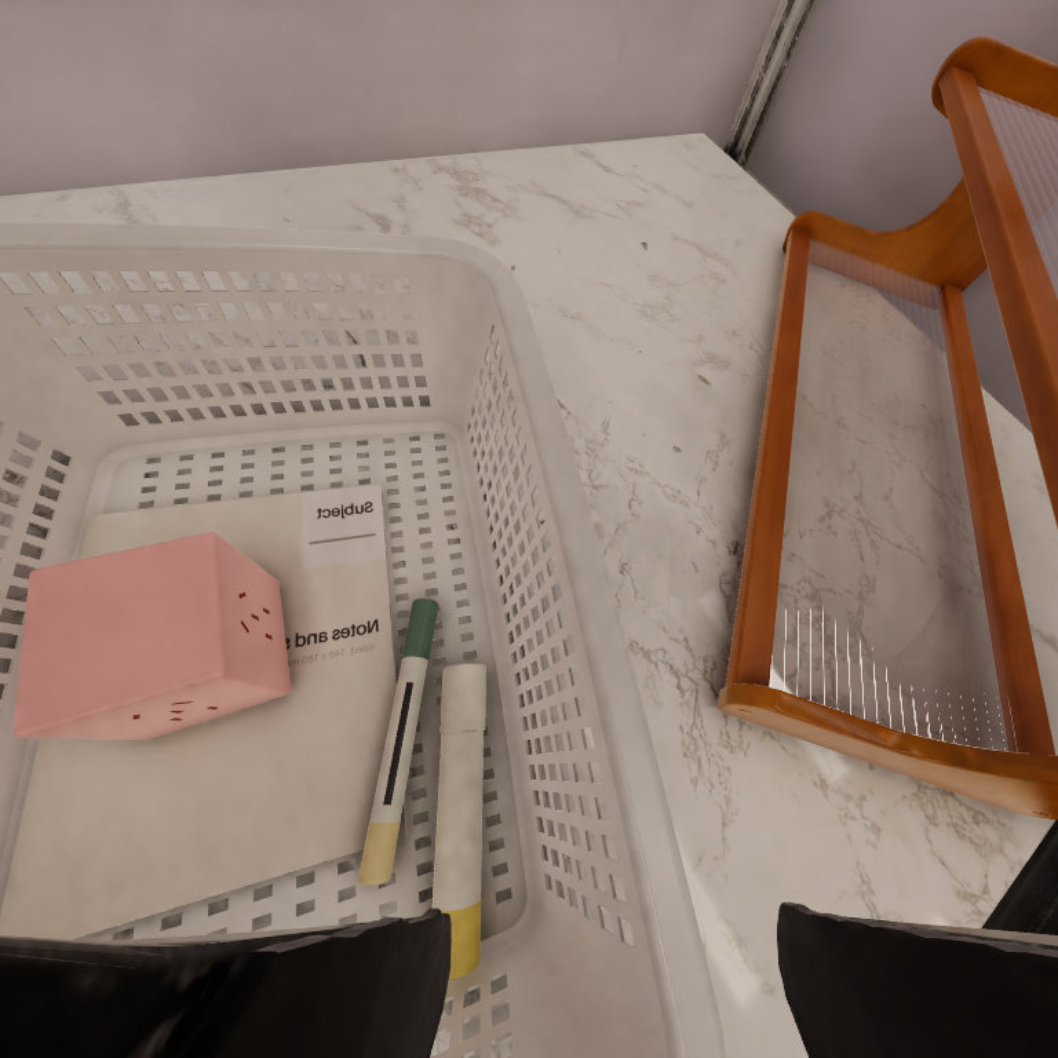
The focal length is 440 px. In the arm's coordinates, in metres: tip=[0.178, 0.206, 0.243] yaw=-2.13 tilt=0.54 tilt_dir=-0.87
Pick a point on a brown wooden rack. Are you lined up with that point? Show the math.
Brown wooden rack: pixel (930, 652)
Where the gripper would land: (535, 801)
Gap right in the image ~ 0.232 m
Gap up in the image ~ 0.073 m
Image right, in the arm's axes = (cos(yaw), sin(yaw)) = (cos(-2.13), sin(-2.13)) = (-0.531, -0.848)
Image up, in the arm's axes = (-sin(yaw), cos(yaw)) = (0.848, -0.531)
Move = gap right * image right + gap up * image up = 0.232 * (-0.531, -0.848) + 0.073 * (0.848, -0.531) = (-0.061, -0.235) m
New position = tip + move = (0.178, 0.206) + (-0.061, -0.235) = (0.117, -0.029) m
Distance to move = sqrt((-0.061)**2 + (-0.235)**2) = 0.243 m
Lined up (within 0.02 m)? 0.243 >= 0.02, so no
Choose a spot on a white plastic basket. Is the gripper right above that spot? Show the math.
White plastic basket: pixel (456, 299)
Where the gripper would land: (535, 801)
Gap right in the image ~ -0.059 m
Gap up in the image ~ 0.234 m
Image right, in the arm's axes = (cos(yaw), sin(yaw)) = (cos(-2.13), sin(-2.13)) = (-0.531, -0.848)
Image up, in the arm's axes = (-sin(yaw), cos(yaw)) = (0.848, -0.531)
Move = gap right * image right + gap up * image up = -0.059 * (-0.531, -0.848) + 0.234 * (0.848, -0.531) = (0.230, -0.074) m
New position = tip + move = (0.178, 0.206) + (0.230, -0.074) = (0.408, 0.132) m
Distance to move = sqrt(0.230**2 + (-0.074)**2) = 0.242 m
Lined up (within 0.02 m)? 0.242 >= 0.02, so no
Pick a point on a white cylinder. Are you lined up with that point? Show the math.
White cylinder: pixel (460, 885)
Where the gripper would land: (535, 801)
Gap right in the image ~ -0.030 m
Gap up in the image ~ -0.028 m
Image right, in the arm's axes = (cos(yaw), sin(yaw)) = (cos(-2.13), sin(-2.13)) = (-0.531, -0.848)
Image up, in the arm's axes = (-sin(yaw), cos(yaw)) = (0.848, -0.531)
Move = gap right * image right + gap up * image up = -0.030 * (-0.531, -0.848) + (-0.028) * (0.848, -0.531) = (-0.008, 0.040) m
New position = tip + move = (0.178, 0.206) + (-0.008, 0.040) = (0.170, 0.246) m
Distance to move = sqrt((-0.008)**2 + 0.040**2) = 0.041 m
Lined up (within 0.02 m)? 0.041 >= 0.02, so no
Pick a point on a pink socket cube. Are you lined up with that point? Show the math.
Pink socket cube: pixel (104, 678)
Where the gripper would land: (535, 801)
Gap right in the image ~ -0.153 m
Gap up in the image ~ 0.042 m
Image right, in the arm's axes = (cos(yaw), sin(yaw)) = (cos(-2.13), sin(-2.13)) = (-0.531, -0.848)
Image up, in the arm's axes = (-sin(yaw), cos(yaw)) = (0.848, -0.531)
Move = gap right * image right + gap up * image up = -0.153 * (-0.531, -0.848) + 0.042 * (0.848, -0.531) = (0.117, 0.107) m
New position = tip + move = (0.178, 0.206) + (0.117, 0.107) = (0.295, 0.313) m
Distance to move = sqrt(0.117**2 + 0.107**2) = 0.159 m
Lined up (within 0.02 m)? 0.159 >= 0.02, so no
